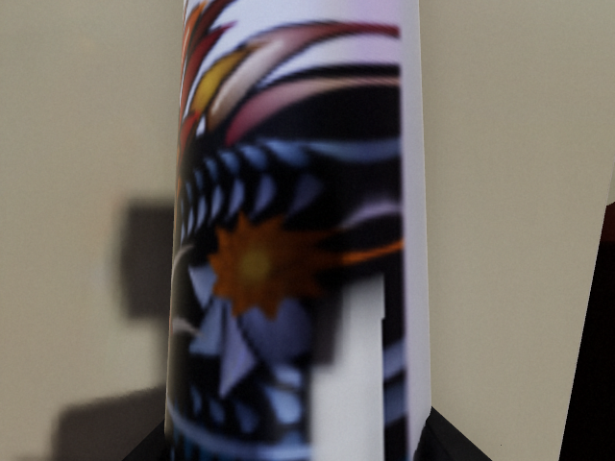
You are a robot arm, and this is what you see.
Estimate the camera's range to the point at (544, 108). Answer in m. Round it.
0.14 m.
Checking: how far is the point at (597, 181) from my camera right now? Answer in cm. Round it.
14 cm.
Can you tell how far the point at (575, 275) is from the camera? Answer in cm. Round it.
14 cm.
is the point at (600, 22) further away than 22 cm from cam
No.
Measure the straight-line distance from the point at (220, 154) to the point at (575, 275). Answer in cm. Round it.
11 cm.
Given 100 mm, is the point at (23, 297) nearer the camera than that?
No.
